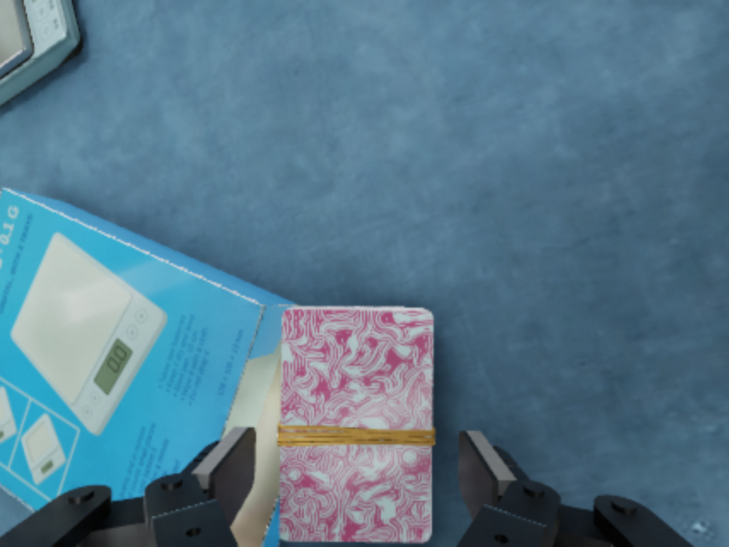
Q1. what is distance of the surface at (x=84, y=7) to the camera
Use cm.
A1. 23.0 centimeters.

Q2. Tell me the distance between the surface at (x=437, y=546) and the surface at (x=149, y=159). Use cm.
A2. 23.5 centimeters.

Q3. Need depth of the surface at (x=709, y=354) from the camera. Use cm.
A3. 13.5 centimeters.

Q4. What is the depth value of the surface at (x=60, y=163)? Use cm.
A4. 23.2 centimeters.

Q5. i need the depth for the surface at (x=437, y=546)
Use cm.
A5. 16.0 centimeters.

